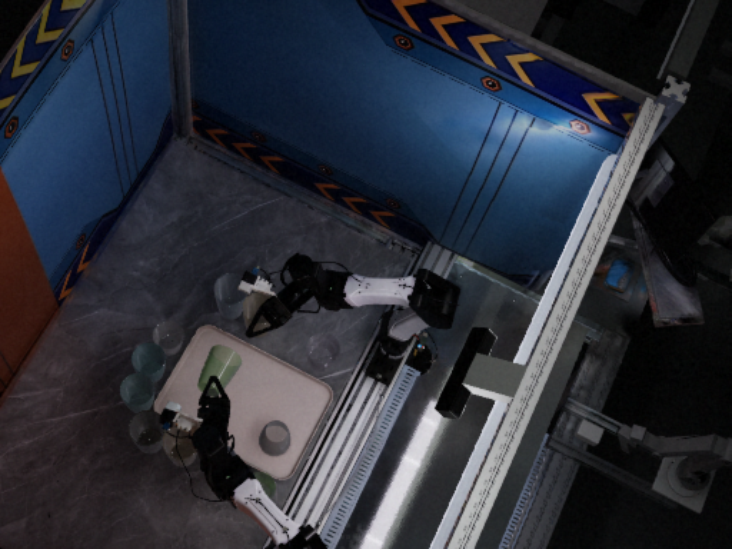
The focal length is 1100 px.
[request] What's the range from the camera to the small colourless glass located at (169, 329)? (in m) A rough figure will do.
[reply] 2.7 meters.
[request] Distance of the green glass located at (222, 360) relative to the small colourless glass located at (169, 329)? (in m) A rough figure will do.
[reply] 0.3 meters.
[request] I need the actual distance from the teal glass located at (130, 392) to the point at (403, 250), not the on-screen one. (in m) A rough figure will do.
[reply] 0.8 meters.
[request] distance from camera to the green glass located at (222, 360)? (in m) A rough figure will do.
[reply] 2.4 meters.
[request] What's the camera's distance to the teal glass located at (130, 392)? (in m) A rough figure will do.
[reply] 2.6 meters.
